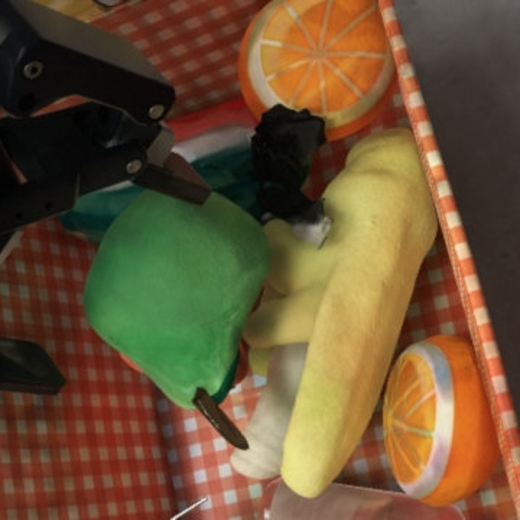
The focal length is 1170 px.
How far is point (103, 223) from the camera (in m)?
0.457
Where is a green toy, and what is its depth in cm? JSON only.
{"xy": [158, 285], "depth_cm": 39.6}
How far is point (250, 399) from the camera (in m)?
0.475
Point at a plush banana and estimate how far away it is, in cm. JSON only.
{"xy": [332, 371], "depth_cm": 39.6}
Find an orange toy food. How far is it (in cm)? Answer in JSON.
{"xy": [428, 425], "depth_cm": 38.0}
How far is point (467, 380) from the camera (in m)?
0.376
